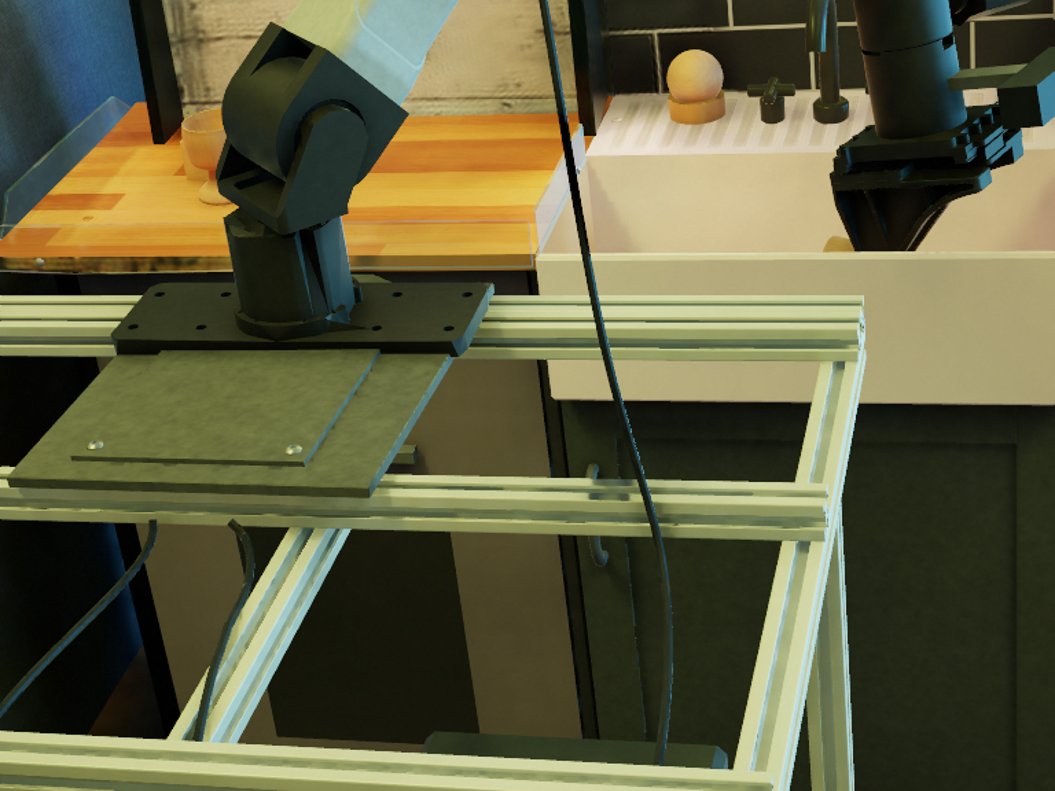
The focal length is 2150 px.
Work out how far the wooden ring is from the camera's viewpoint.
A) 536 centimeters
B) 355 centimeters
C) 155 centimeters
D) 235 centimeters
C
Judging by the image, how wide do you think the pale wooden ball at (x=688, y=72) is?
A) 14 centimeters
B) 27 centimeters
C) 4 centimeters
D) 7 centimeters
C
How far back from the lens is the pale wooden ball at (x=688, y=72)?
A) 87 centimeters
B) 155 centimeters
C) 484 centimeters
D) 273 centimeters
B
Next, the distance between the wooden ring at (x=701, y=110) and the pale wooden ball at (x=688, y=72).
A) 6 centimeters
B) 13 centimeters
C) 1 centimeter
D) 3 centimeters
D
